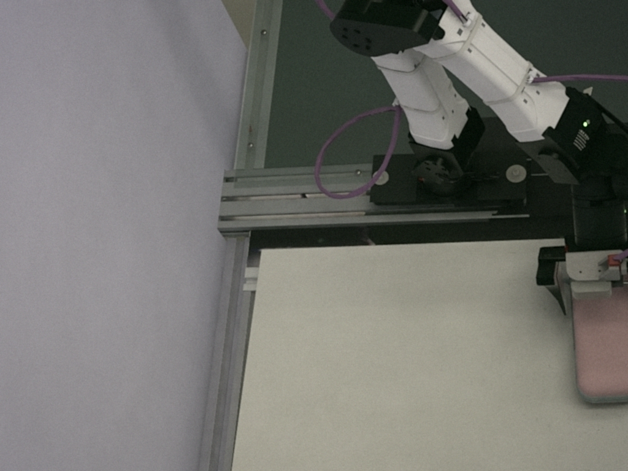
> I'd like the distance from the camera to the point at (228, 230).
A: 0.8 m
B: 1.7 m
B
> If I'm looking through this camera, how far away is the point at (490, 168)?
A: 2.4 m
B: 1.0 m
C: 3.7 m
D: 1.6 m
D
> What is the depth value of the point at (110, 452)?
A: 0.7 m
B: 2.7 m
C: 1.3 m
C
> The point at (228, 230) and the point at (110, 452): distance?
A: 0.2 m
B: 0.9 m
C: 0.4 m
C
> What depth does the camera see the point at (446, 421) at?
A: 1.5 m
B: 3.2 m
A
> Estimate how far from the lens the point at (514, 291) is.
A: 1.5 m
B: 0.8 m
A
> Range to the point at (119, 112)?
A: 5.9 m
B: 1.4 m
C: 2.9 m
B
> distance camera the point at (452, 401)
A: 0.9 m
B: 1.5 m
B
